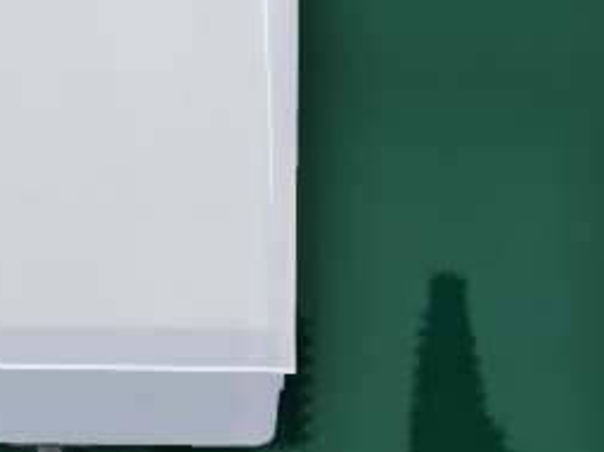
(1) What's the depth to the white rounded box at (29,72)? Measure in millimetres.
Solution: 122 mm, roughly.
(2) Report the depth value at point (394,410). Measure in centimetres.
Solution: Approximately 14.0 cm.
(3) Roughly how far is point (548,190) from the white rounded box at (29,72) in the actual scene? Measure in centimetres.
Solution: That's roughly 5.0 cm.
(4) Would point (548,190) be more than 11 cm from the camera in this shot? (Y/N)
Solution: Y
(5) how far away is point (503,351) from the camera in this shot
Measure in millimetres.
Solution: Somewhere near 141 mm.
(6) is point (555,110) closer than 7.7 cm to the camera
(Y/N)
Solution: N
